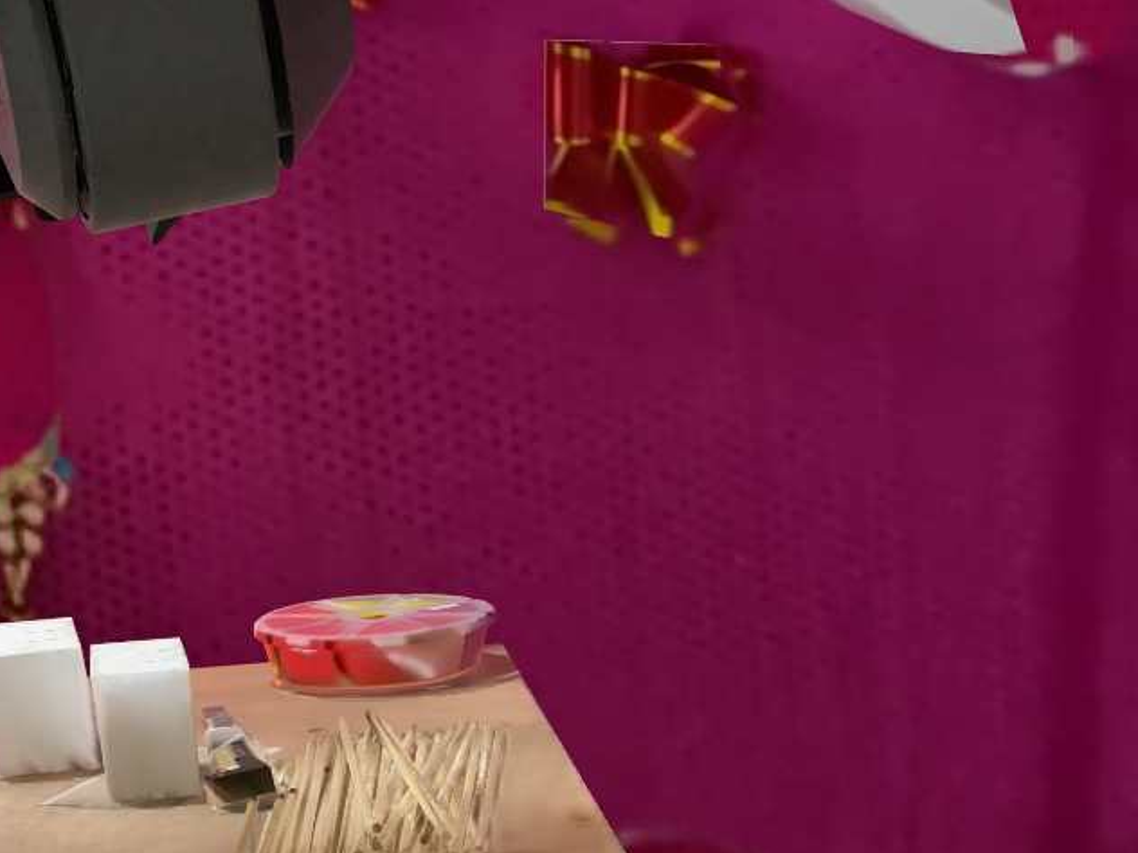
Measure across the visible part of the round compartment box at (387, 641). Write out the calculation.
Physical span ≈ 10.0 cm
Edge pixels: (261, 641), (484, 641)
Span in the image = 484 − 261 = 223 px
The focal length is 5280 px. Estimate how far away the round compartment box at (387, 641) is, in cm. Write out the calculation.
Distance from the camera = focal length × physical span / span in the image = 5280 × 10.0 / 223 = 236.8 cm
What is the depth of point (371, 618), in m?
2.378
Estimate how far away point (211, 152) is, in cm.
149.7
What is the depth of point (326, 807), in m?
2.093
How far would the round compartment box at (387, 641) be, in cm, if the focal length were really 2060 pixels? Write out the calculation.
Distance from the camera = focal length × physical span / span in the image = 2060 × 10.0 / 223 = 92.4 cm
